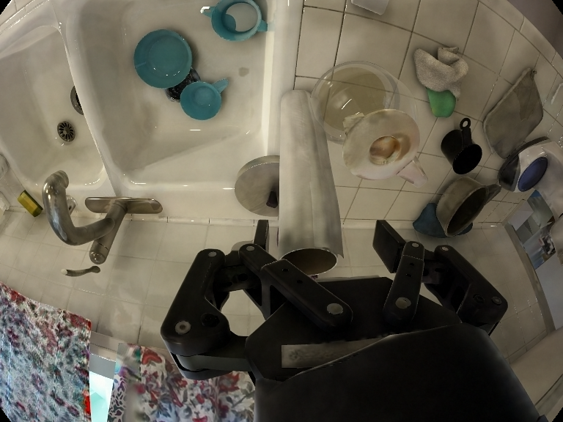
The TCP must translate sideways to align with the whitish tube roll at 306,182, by 0.9cm left.
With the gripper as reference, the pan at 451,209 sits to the right.
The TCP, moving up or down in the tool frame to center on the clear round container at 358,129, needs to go 6.9cm up.
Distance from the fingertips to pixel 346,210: 40.7cm.
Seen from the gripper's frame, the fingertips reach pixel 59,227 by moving 37.1cm left, 4.3cm down and 7.1cm forward.
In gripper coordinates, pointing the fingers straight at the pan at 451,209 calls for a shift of 36.0cm right and 8.7cm down.
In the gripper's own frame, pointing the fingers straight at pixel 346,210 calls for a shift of 13.0cm right and 13.1cm down.
